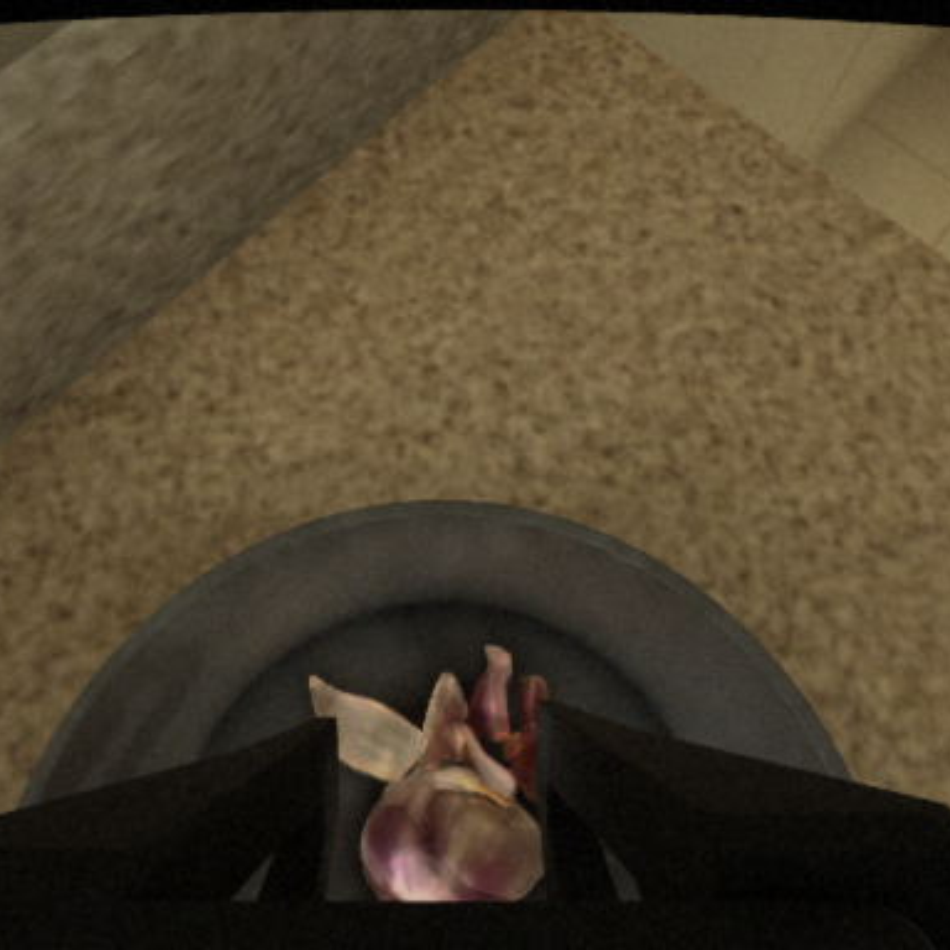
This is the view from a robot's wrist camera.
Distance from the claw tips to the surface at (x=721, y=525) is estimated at seventeen centimetres.
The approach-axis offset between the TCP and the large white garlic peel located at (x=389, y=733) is ten centimetres.
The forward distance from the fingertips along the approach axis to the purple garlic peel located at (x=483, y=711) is ten centimetres.
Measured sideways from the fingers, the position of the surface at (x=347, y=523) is two centimetres to the left.
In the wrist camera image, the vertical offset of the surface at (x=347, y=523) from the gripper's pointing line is two centimetres up.
